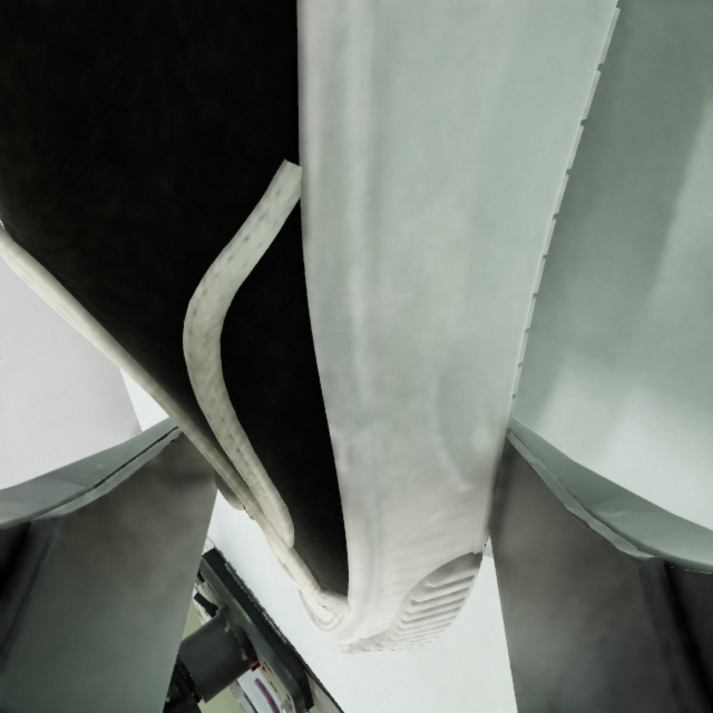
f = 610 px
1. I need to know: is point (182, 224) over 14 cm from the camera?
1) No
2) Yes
1
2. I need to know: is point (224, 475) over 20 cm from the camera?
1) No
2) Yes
1
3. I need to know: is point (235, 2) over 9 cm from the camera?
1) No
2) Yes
1
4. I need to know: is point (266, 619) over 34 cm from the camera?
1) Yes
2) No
1
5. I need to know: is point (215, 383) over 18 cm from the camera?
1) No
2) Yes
1
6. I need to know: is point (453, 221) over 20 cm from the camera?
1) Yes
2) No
2
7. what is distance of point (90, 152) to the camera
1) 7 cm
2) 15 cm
1
